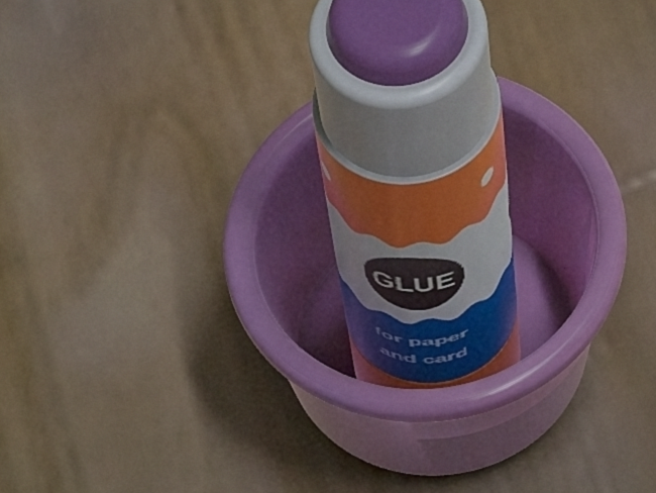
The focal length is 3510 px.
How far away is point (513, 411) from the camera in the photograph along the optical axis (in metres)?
0.545

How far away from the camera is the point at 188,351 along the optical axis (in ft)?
1.916

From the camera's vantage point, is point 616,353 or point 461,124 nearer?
point 461,124

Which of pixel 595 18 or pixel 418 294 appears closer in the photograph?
pixel 418 294

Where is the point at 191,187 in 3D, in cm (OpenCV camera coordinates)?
(-2.3, -1.0, 60.0)

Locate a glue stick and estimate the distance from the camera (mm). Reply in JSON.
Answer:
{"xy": [374, 105], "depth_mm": 486}

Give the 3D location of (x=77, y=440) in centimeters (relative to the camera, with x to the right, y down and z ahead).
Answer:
(-4.1, 3.2, 57.7)

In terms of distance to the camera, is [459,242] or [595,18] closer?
[459,242]

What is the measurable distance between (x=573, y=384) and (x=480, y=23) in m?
0.091

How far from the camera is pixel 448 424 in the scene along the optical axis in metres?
0.542

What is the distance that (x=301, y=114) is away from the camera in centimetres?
55.9

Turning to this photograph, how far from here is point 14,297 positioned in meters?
0.592

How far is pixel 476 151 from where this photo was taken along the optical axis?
19.79 inches

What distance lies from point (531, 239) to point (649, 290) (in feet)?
0.070

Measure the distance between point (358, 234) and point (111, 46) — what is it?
111 millimetres

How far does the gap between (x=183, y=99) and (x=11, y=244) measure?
0.131ft

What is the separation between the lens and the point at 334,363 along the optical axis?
1.887ft

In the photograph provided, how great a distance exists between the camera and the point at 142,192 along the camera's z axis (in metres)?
0.600
